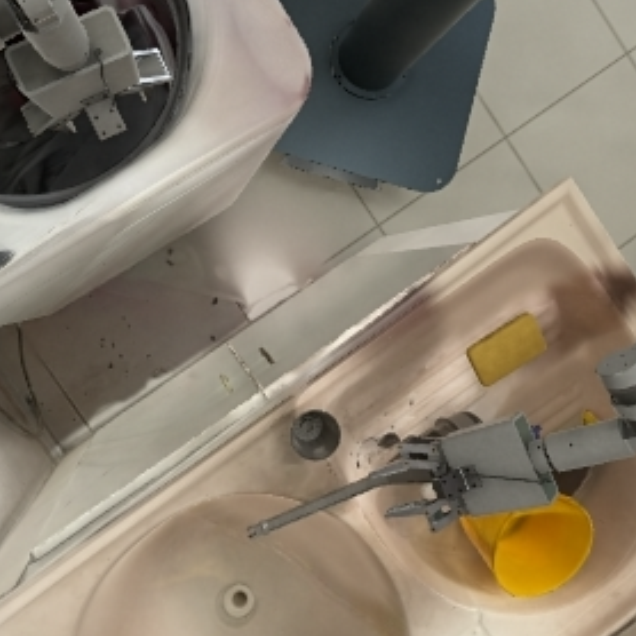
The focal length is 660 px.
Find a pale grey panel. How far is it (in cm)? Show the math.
Position in the image: (168, 440)
Edges: (54, 504), (245, 370)
Span in pixels = √((245 − 54)² + (504 − 370)²) = 233 px
Actual span ≈ 38.3 cm
Depth = focal length × actual span ÷ span in pixels = 660 × 38.3 ÷ 233 = 108.5 cm
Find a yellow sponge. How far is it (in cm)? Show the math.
Position in the image: (488, 353)
Edges: (473, 369), (539, 328)
Span in pixels = √((539 − 473)² + (369 − 328)²) = 78 px
Actual span ≈ 11.7 cm
Depth = focal length × actual span ÷ span in pixels = 660 × 11.7 ÷ 78 = 99.0 cm
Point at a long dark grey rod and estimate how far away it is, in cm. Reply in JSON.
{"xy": [399, 477], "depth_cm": 90.0}
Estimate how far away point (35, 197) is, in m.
0.860
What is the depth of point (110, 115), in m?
0.632
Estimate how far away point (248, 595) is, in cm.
109.1
